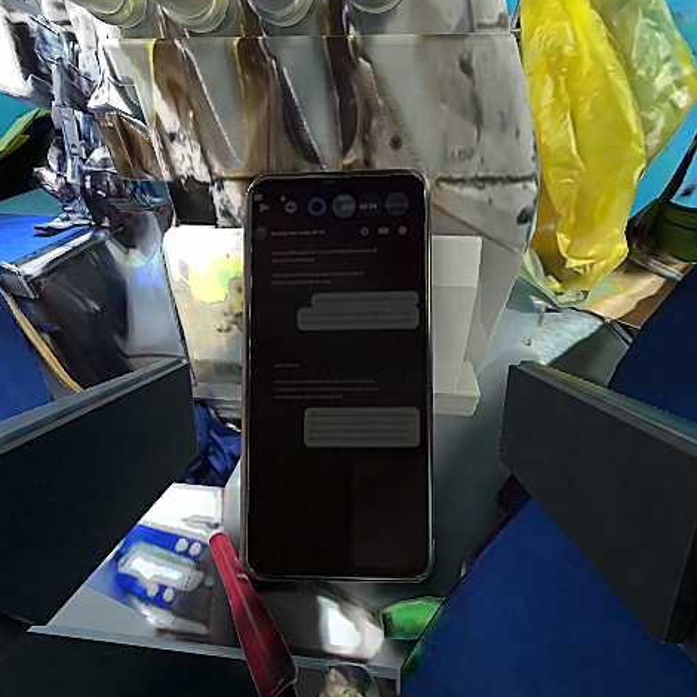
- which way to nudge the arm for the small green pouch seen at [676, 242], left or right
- Right
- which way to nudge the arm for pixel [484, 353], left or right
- Right
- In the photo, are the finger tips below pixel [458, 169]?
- Yes
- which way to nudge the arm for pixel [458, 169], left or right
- Right
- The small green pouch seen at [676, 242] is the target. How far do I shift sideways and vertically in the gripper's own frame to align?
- Right by 13.1 inches, up by 3.0 inches
